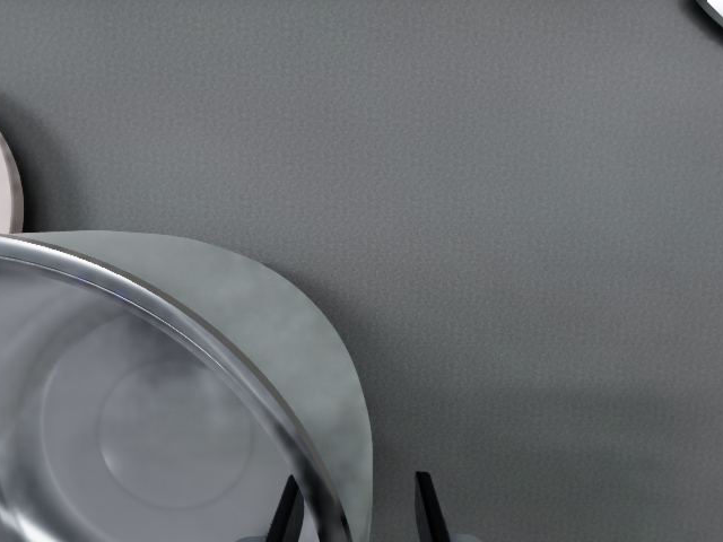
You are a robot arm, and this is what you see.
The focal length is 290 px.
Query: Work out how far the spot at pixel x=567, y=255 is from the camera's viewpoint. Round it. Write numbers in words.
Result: twenty-one centimetres
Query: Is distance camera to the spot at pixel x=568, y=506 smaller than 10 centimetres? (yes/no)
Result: no
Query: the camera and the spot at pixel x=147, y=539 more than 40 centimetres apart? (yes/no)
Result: no
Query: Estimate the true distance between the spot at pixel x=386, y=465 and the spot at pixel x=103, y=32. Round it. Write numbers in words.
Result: thirty-nine centimetres
